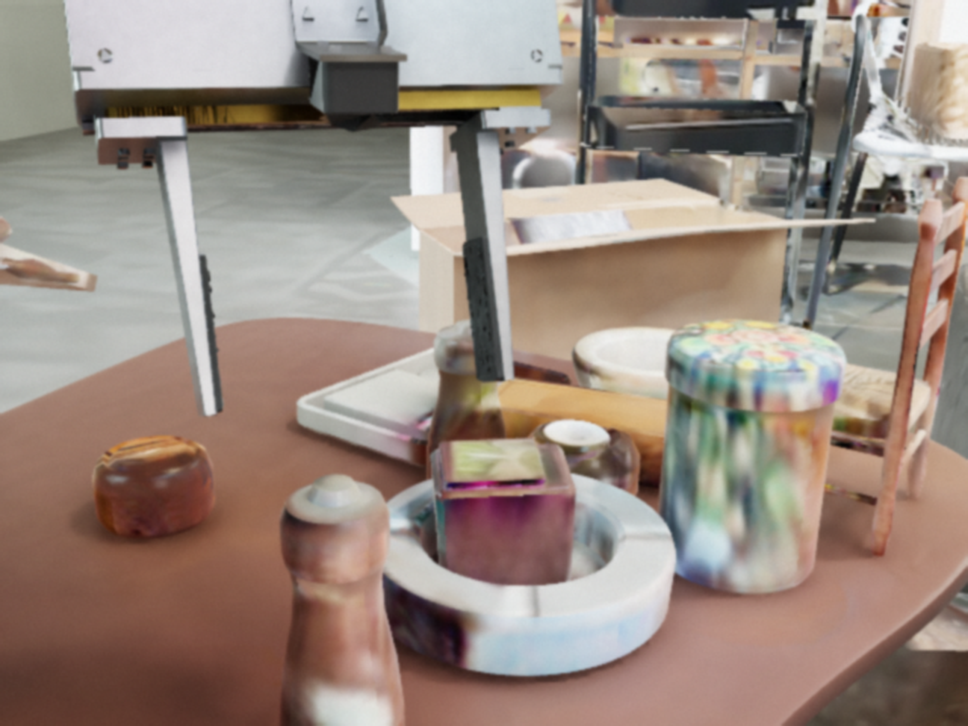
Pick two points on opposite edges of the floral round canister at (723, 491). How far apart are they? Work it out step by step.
Physical size ≈ 8.5 cm
Endpoints: (659, 484), (822, 502)
Size in the image = √((822 - 659)² + (502 - 484)²) = 164 px
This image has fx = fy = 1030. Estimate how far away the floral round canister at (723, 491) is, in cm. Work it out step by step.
Distance from the camera = focal length × physical size / size in the image = 1030 × 8.5 / 164 = 53.4 cm
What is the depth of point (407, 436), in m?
0.680
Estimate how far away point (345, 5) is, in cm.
34.1
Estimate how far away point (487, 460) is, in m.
0.524
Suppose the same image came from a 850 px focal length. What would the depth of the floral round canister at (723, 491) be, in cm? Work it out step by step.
Distance from the camera = focal length × physical size / size in the image = 850 × 8.5 / 164 = 44.1 cm
